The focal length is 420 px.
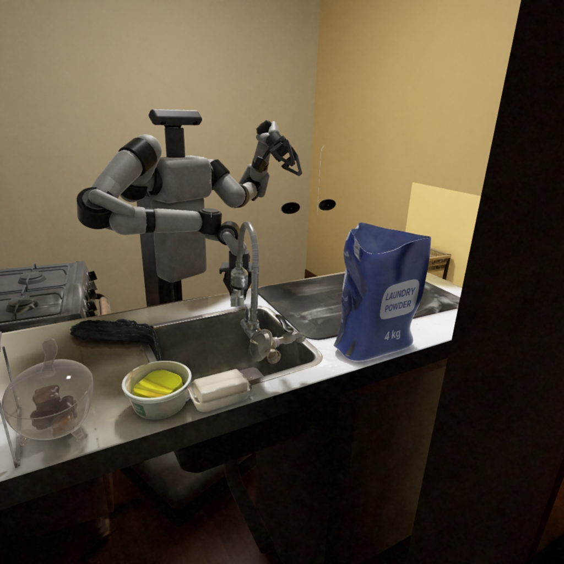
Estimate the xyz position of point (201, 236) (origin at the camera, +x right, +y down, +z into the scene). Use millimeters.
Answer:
(-284, -162, 1486)

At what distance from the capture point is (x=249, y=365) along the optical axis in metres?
1.303

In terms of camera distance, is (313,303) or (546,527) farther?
(546,527)

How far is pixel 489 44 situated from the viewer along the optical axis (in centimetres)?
211.6

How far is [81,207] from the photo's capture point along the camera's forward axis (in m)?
1.000

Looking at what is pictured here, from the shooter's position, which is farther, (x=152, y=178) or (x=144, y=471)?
(x=144, y=471)

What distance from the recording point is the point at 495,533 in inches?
50.86

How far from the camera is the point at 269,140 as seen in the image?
54.89 inches

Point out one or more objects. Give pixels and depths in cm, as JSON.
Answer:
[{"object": "flexible neck tap spout", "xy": [239, 270], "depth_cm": 108.2}, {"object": "black cloth", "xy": [119, 334], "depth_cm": 106.8}, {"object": "translucent kitchenware", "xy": [38, 393], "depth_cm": 67.5}, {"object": "blue detergent bag", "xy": [389, 273], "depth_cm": 93.5}, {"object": "translucent round container", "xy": [52, 426], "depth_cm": 67.7}]

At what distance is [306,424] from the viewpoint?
3.501ft

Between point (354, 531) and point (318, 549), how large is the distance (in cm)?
22.0

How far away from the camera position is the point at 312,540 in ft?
4.115

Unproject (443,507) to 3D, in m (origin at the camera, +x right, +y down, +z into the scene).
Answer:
(0.403, 0.564, 1.055)

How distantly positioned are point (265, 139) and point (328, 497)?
1.100m

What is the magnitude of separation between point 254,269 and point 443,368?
2.523ft

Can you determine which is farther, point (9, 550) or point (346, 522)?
point (9, 550)

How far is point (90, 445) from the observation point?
2.414 ft

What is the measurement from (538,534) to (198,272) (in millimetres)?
1524
